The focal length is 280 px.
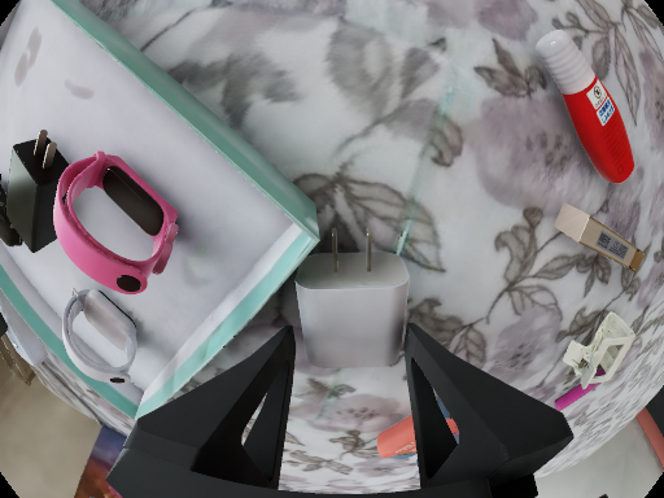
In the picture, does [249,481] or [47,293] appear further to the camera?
[47,293]

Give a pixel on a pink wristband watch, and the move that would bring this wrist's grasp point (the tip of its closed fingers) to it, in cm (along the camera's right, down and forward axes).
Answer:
[66,228], offset (-9.7, -4.3, -5.1)

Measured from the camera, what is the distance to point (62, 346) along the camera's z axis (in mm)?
145

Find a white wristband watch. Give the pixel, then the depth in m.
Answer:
(121,337), 0.138 m

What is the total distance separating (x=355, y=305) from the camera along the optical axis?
9.7cm

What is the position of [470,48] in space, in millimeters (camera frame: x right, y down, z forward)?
(55, -80, 79)

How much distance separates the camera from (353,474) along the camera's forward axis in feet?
0.79

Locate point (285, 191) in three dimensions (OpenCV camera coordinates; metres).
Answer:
(-0.016, -0.020, 0.093)

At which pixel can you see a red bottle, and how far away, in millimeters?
(607,142), 71 millimeters

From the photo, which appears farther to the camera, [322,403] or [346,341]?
[322,403]

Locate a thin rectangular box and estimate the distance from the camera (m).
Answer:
(568, 218), 0.098 m

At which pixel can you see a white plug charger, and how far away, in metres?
[340, 300], 0.096 metres

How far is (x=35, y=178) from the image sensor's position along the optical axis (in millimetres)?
76

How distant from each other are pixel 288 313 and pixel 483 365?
0.428 ft

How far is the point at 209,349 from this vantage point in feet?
0.38

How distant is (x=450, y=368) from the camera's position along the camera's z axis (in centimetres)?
6.6

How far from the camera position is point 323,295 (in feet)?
0.31

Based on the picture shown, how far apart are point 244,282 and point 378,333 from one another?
0.210 feet

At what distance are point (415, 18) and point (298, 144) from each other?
0.07 meters

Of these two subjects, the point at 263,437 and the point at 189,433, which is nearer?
the point at 189,433

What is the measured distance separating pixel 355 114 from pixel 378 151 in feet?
0.05

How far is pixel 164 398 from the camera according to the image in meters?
0.14
